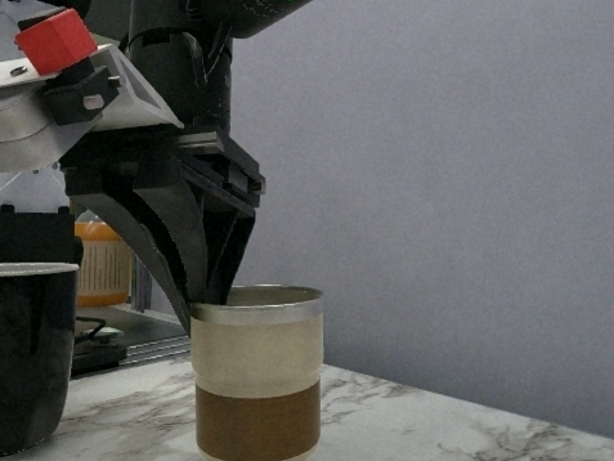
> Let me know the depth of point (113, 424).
345 millimeters.
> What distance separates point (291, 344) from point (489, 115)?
324 millimeters.
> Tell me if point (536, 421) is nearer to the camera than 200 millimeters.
Nope.
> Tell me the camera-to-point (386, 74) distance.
530 millimeters.
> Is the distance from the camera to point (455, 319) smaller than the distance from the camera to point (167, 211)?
Nope.
